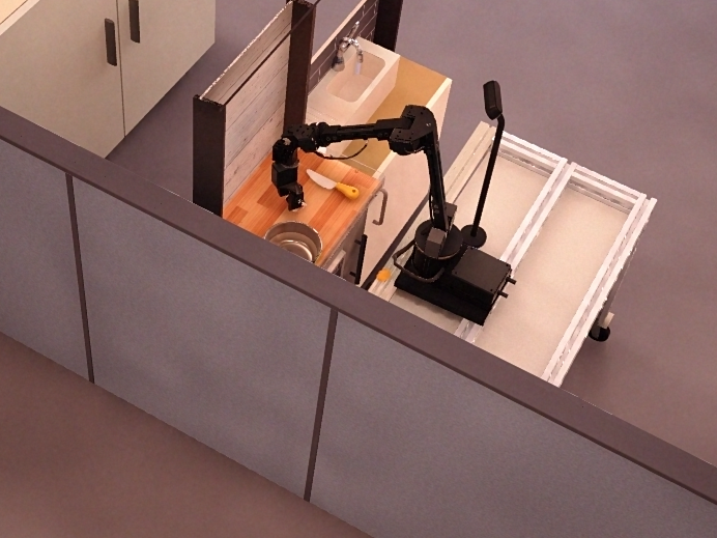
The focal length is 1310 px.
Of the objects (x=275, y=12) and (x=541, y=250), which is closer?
(x=541, y=250)

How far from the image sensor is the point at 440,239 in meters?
2.556

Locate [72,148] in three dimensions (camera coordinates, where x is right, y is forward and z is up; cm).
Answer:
(-54.7, 250.8, 22.9)

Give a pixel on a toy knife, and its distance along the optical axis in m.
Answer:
(314, 176), 2.822 m

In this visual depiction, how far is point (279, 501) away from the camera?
2.928 metres

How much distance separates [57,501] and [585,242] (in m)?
1.285

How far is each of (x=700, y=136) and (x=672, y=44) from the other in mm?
382

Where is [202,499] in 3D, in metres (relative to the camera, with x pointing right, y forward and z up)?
(-0.346, 2.912, -0.511)

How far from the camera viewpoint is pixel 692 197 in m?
3.619

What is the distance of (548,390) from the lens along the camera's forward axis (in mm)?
2281

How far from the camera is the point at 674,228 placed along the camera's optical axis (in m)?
3.542

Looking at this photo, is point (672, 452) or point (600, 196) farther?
point (600, 196)

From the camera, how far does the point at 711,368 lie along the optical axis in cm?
327.1

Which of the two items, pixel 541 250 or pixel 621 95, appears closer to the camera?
pixel 541 250

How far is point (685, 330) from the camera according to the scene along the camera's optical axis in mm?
3336

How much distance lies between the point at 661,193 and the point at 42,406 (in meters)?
1.751

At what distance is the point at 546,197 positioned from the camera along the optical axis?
288.5cm

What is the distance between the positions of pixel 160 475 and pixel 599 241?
1.103 metres
